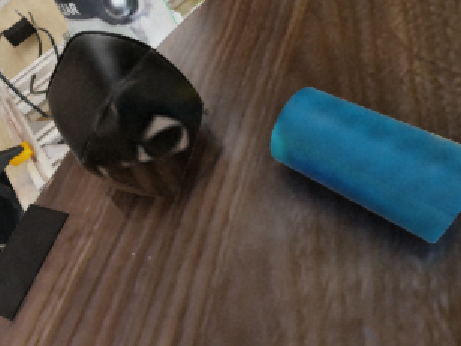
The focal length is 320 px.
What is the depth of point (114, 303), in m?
0.129
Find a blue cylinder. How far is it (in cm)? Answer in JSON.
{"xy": [391, 168], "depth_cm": 9.3}
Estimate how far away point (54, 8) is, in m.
0.795
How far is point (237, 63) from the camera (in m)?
0.170
